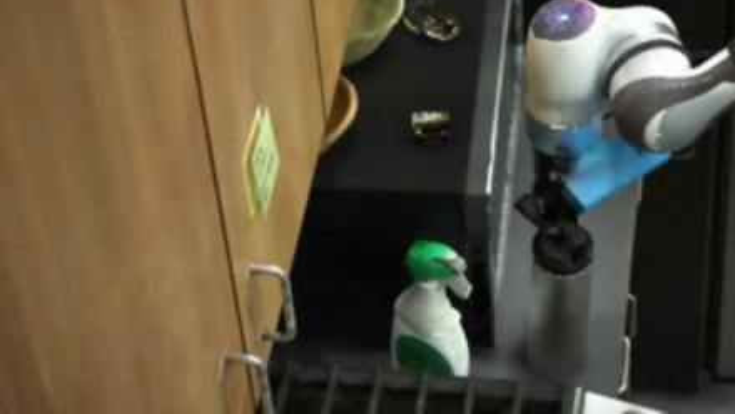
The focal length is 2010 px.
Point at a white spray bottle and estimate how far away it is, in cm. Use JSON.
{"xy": [423, 346], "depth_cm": 248.9}
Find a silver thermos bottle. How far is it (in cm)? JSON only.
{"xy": [560, 292], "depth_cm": 247.0}
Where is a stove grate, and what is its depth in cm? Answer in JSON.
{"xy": [533, 396], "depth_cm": 247.0}
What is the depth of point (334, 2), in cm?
222.4
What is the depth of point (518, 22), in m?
2.876
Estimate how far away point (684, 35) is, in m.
2.992
